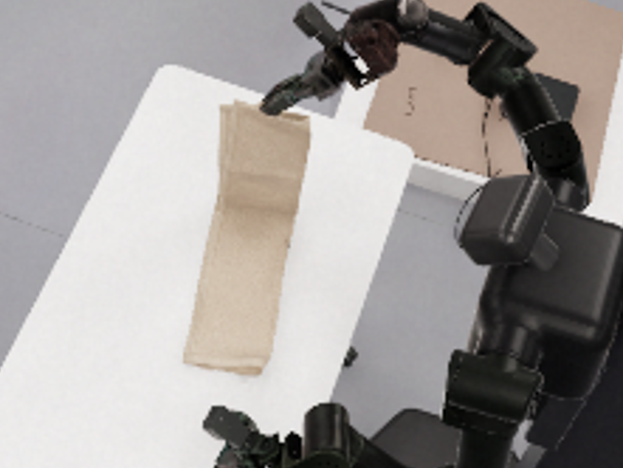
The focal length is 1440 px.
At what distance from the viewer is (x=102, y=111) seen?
4.119 m

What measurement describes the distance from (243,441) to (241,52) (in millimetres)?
2124

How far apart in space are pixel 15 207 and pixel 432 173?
1.156 metres

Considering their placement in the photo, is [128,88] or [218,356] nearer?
[218,356]

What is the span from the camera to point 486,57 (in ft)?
8.739

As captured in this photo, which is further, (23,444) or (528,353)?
(23,444)

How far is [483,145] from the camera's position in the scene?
410.7 cm

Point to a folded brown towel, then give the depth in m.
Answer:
(218,317), 2.819 m

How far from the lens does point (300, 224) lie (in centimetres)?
300.8

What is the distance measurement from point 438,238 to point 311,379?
1308 mm

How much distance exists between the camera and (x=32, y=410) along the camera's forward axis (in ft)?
8.736

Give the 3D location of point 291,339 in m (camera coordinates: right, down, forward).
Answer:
(-0.039, 0.208, 2.840)

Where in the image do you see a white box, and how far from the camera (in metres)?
[615, 201], 4.068 metres

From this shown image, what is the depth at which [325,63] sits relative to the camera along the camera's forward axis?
2.531 metres

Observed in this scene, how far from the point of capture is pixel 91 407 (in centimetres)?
268.5

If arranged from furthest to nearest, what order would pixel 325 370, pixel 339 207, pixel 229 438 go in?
pixel 339 207, pixel 325 370, pixel 229 438

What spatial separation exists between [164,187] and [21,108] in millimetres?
1219

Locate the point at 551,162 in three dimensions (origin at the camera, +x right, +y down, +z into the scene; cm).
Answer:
(40.2, -12.1, 242.8)

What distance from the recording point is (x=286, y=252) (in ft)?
9.634
